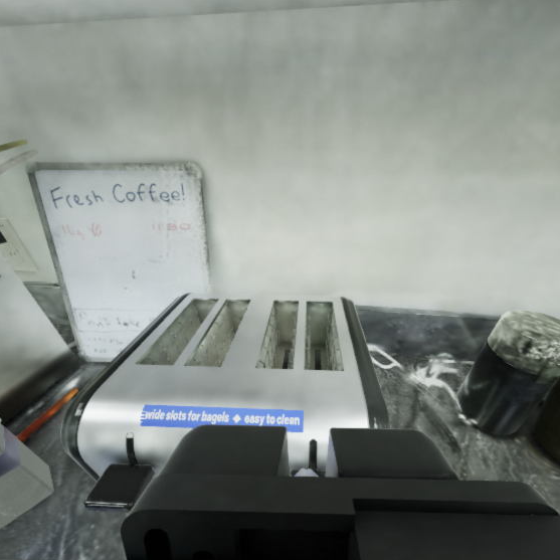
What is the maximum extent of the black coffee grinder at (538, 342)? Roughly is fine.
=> 19 cm
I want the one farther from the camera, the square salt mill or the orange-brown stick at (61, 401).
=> The orange-brown stick
